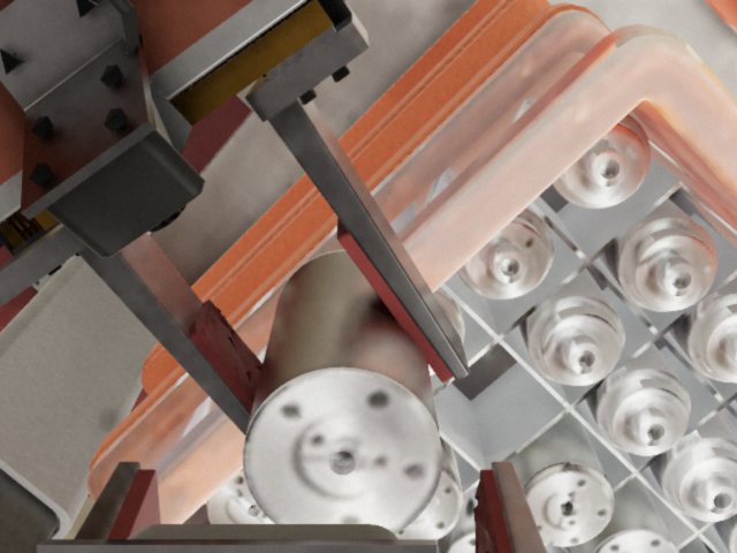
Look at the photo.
Check which of the stepped metal cylinder at 712,453 and the point at 293,20 is farther from the camera.
The stepped metal cylinder at 712,453 sits farther back.
how far is it the stepped metal cylinder at 712,453 to the point at 388,229
(in inches)
My estimate is 9.4 inches.
Report the depth value at the point at 267,404. (in inches)
The depth is 7.2 inches.
whether the point at 480,292 is farther from the viewer than the point at 388,229
(yes/no)
Yes
What's the depth to the point at 295,107, in inches?
About 7.8 inches from the camera.
Under 39 inches from the camera, the point at 96,490? (yes/no)
Yes
Camera distance of the point at 366,202, in inches?
8.3 inches from the camera.
What distance is there between the point at 293,20 and the point at 295,107, in inches?
Best guess: 0.7 inches.
